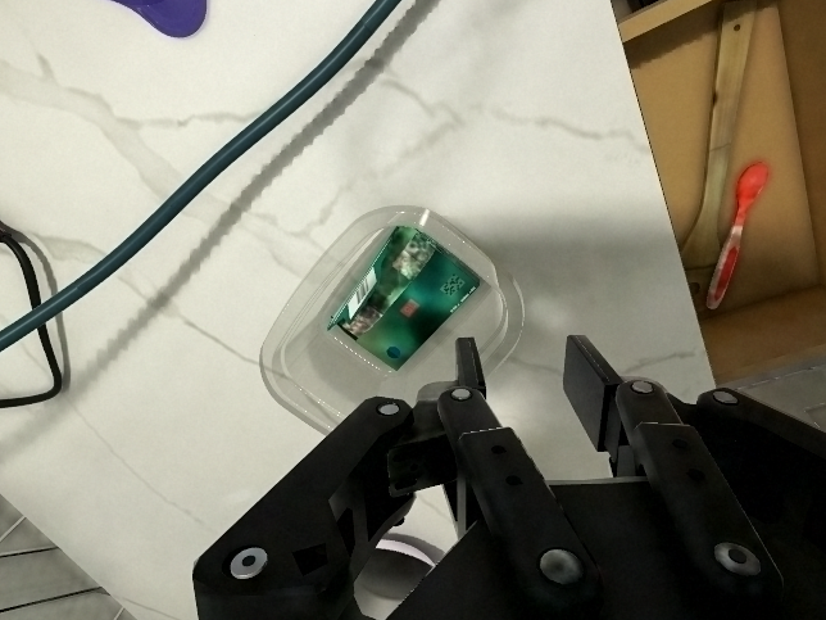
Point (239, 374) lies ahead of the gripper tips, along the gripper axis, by 19.2 centimetres.
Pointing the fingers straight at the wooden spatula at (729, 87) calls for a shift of 22.7 centimetres right and 11.0 centimetres up.
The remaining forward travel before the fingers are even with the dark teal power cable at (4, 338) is 8.6 centimetres.
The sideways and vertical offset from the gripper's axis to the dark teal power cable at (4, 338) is 25.0 centimetres left and 2.5 centimetres down.
